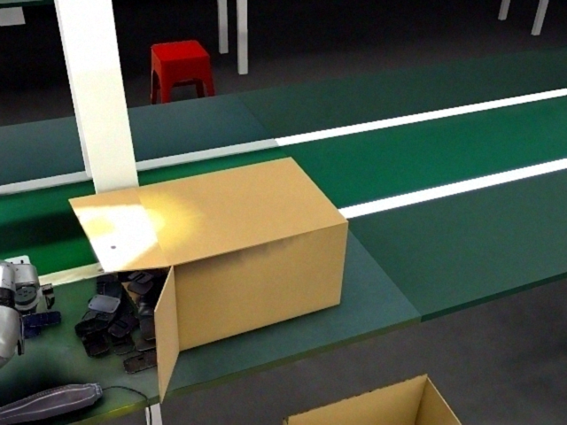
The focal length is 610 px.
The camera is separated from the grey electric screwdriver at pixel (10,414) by 1.09 metres.
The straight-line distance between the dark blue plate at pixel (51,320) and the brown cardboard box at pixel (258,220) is 0.50 metres.
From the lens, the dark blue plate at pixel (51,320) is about 1.32 metres away.
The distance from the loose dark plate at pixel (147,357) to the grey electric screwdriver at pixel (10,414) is 0.27 metres.
